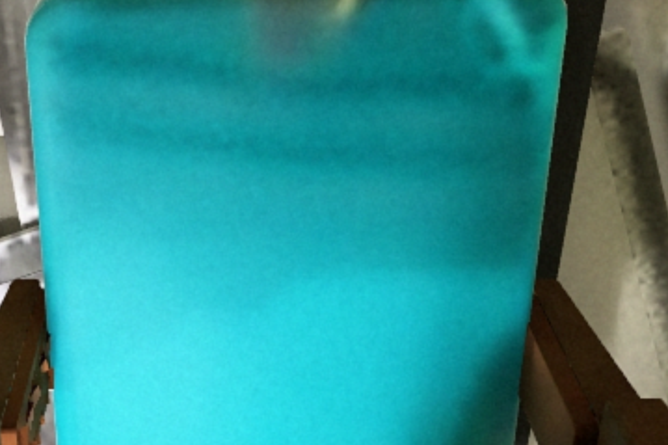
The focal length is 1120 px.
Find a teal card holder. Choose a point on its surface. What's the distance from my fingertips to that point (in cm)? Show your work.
Where the fingertips would meet: at (284, 319), depth ≈ 17.1 cm
Teal card holder: at (198, 161), depth ≈ 14.6 cm
Forward = object depth - fingertip depth = 14.6 - 17.1 = -2.5 cm
Right of the fingertips ≈ -1.3 cm
Down from the fingertips ≈ -2.3 cm
Straight-line distance = √(forward² + right² + down²) = √((-2.5)² + (-1.3)² + (-2.3)²) = 3.6 cm
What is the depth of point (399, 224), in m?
0.150
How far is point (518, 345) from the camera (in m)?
0.159
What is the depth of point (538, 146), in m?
0.145
